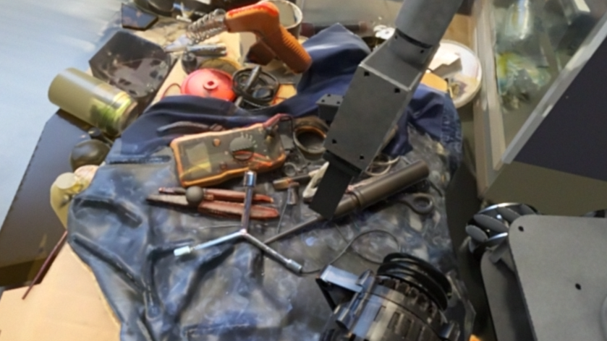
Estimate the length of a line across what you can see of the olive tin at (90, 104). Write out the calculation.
Physical span ≈ 10.1 cm
Endpoints: (83, 119), (103, 81)
Span in pixels = √((103 - 83)² + (119 - 81)²) = 43 px
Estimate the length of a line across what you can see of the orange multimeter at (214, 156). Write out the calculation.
Physical span ≈ 15.3 cm
Endpoints: (176, 166), (281, 141)
Span in pixels = √((281 - 176)² + (166 - 141)²) = 108 px
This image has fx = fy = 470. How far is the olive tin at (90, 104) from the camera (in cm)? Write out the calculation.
Distance from the camera = focal length × physical span / span in pixels = 470 × 10.1 / 43 = 110.4 cm
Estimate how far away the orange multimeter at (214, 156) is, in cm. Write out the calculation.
Distance from the camera = focal length × physical span / span in pixels = 470 × 15.3 / 108 = 66.6 cm
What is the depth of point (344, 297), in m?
0.525
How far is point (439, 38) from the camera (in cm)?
39.2
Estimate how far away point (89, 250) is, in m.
0.588
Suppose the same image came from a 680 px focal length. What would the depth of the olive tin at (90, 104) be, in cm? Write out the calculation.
Distance from the camera = focal length × physical span / span in pixels = 680 × 10.1 / 43 = 159.7 cm
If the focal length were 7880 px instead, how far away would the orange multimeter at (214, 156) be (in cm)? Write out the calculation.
Distance from the camera = focal length × physical span / span in pixels = 7880 × 15.3 / 108 = 1116.3 cm
